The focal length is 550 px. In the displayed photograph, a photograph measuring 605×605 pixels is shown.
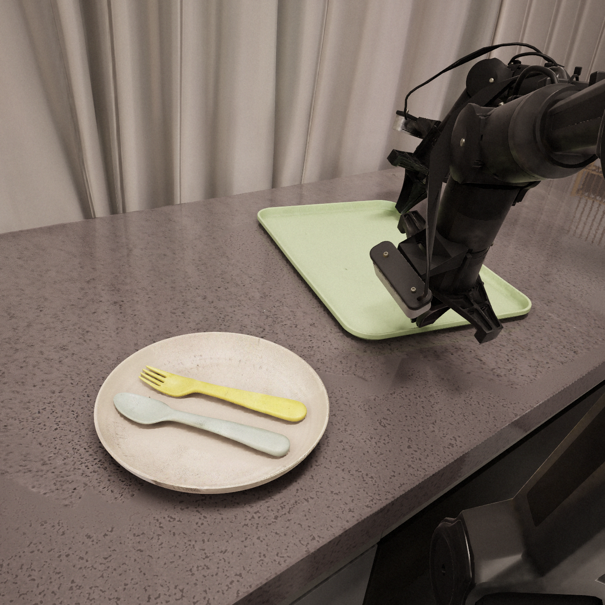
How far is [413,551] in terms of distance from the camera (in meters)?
0.58

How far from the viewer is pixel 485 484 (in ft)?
2.05

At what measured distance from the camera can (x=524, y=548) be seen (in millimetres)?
301

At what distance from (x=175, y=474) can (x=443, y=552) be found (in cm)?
20.5

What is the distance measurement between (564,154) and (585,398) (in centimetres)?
50.0

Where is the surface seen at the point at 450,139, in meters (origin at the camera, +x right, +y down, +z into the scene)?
(0.121, -0.133, 0.451)

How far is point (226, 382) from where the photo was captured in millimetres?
529

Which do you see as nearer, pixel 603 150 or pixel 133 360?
pixel 603 150

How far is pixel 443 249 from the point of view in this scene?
0.48 metres

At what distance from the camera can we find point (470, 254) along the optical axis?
48.3 centimetres

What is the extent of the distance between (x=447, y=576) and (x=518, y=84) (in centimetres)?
33.3

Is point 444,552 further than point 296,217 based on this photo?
No

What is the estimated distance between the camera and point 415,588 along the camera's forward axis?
2.127 ft

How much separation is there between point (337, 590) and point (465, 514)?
226 mm

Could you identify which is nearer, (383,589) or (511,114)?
(511,114)

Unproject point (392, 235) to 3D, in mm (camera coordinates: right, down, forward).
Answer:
(142, -106, 875)

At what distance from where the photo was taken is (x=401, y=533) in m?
0.53

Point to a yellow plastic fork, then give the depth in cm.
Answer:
(188, 384), 51.1 cm

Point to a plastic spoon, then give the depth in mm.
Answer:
[257, 437], 453 mm
